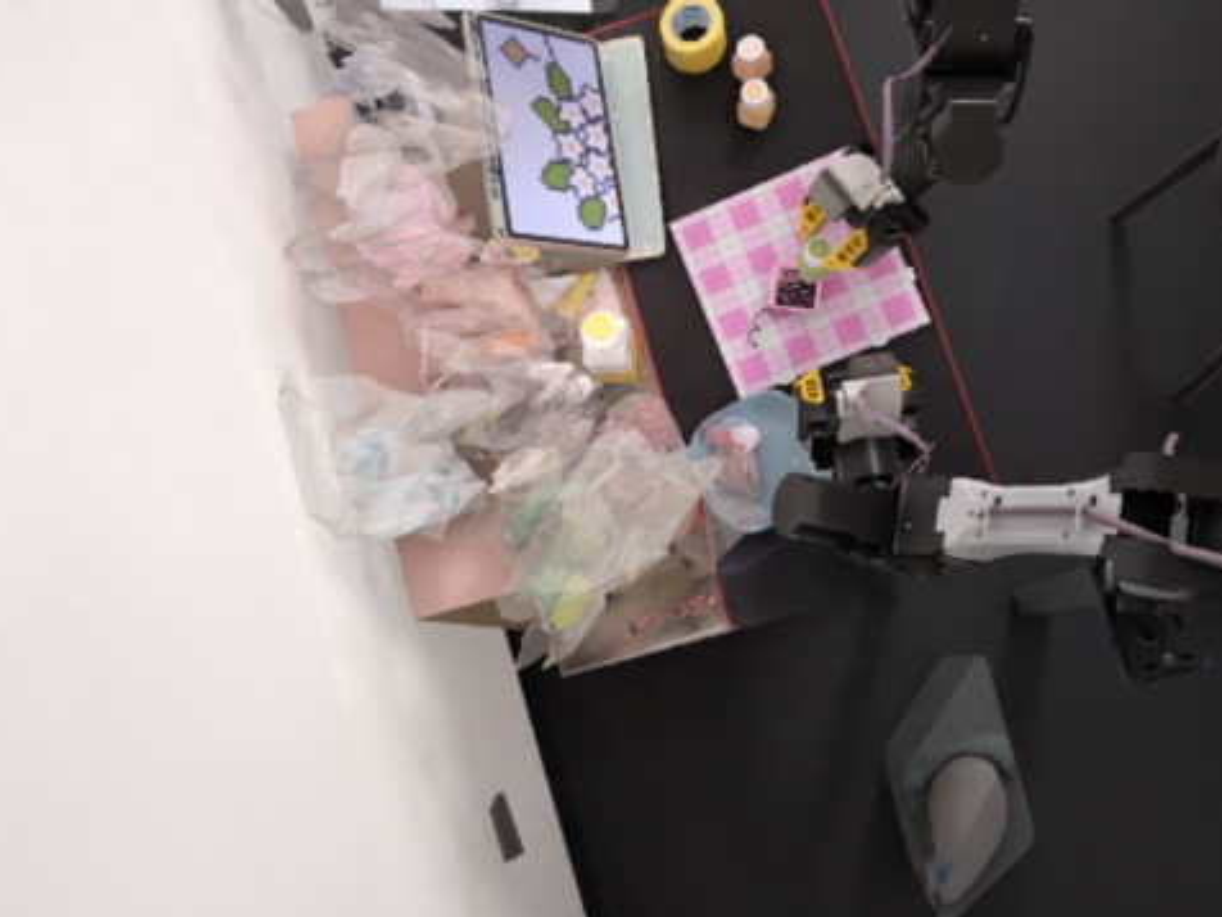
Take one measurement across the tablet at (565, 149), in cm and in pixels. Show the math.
True size ≈ 25.4 cm
Edge pixels: (552, 28), (578, 263)
Size in pixels = √((578 - 552)² + (263 - 28)²) = 236 px
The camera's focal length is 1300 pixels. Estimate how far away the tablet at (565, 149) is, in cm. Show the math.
Depth = focal length × true size / size in pixels = 1300 × 25.4 / 236 = 139.9 cm
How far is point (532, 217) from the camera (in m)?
1.345
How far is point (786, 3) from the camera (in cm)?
142.9
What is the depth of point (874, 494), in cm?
113.6
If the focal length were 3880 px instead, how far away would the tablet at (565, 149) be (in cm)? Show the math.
Depth = focal length × true size / size in pixels = 3880 × 25.4 / 236 = 417.6 cm
